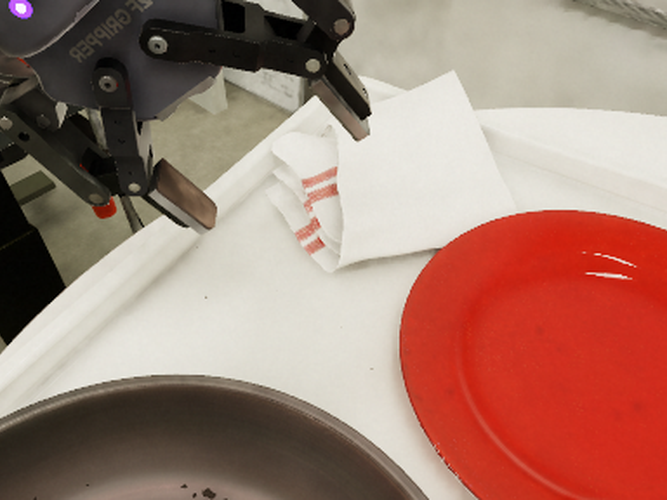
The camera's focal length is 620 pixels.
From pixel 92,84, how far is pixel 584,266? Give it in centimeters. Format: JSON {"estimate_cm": 35.6}
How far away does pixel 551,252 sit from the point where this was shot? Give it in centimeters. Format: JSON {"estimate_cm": 45.1}
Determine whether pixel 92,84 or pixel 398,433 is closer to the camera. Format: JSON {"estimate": "pixel 92,84"}
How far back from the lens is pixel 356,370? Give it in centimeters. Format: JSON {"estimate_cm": 40.0}
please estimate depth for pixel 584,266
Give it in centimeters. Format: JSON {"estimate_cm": 45.0}
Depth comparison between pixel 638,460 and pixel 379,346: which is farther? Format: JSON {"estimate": "pixel 379,346"}
